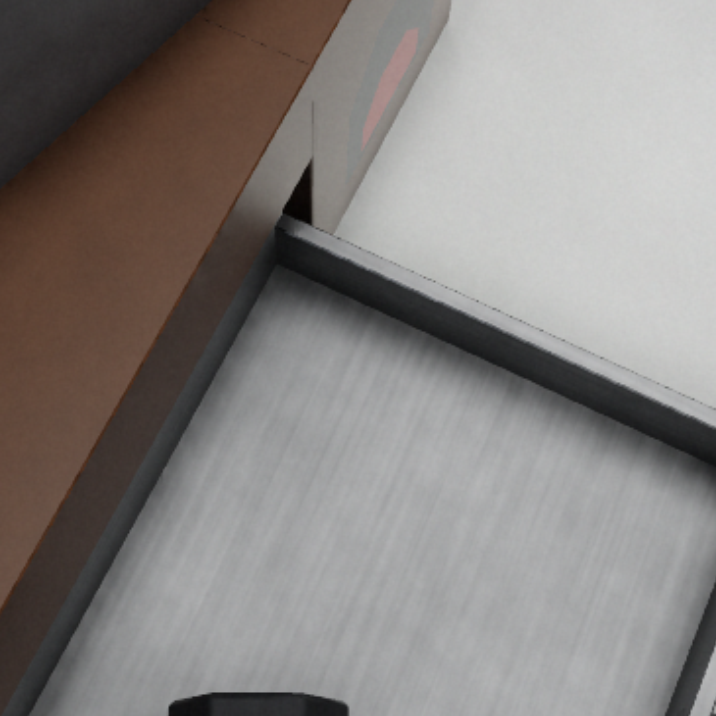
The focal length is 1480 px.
Q1. How far does the camera sit from the surface at (x=75, y=603), in inches?
A1. 8.5 inches.

Q2. How far does the camera sit from the surface at (x=460, y=297), in inches?
A2. 9.0 inches.

Q3. How far does the camera sit from the surface at (x=285, y=385), in inches?
A3. 9.4 inches.

Q4. How far does the camera sit from the surface at (x=522, y=475), in inches?
A4. 9.2 inches.

Q5. How far does the camera sit from the surface at (x=89, y=507), in inches?
A5. 7.2 inches.

Q6. How far does the camera sit from the surface at (x=671, y=483), in inches?
A6. 9.2 inches.

Q7. What's the as-the-crow-flies distance from the surface at (x=460, y=297) to the surface at (x=613, y=185), in inches?
A7. 2.1 inches.

